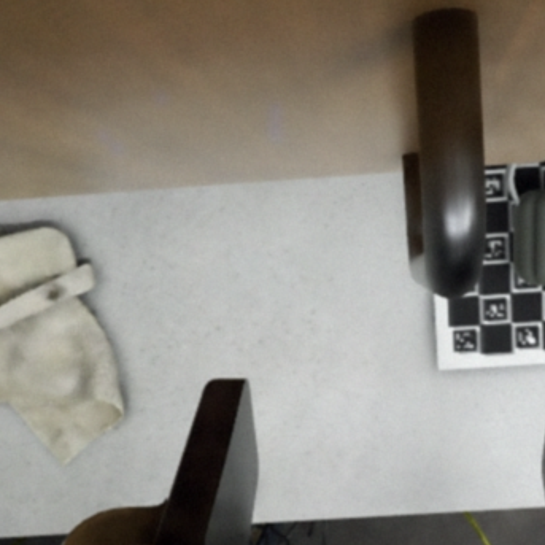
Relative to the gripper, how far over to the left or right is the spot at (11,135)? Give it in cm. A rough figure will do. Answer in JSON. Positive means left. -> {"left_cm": 7}
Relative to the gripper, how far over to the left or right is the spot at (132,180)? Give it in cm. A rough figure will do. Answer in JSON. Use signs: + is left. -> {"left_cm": 7}
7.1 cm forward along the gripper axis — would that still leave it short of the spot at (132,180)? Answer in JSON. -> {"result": true}
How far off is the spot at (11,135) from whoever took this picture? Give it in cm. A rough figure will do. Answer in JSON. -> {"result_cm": 13}
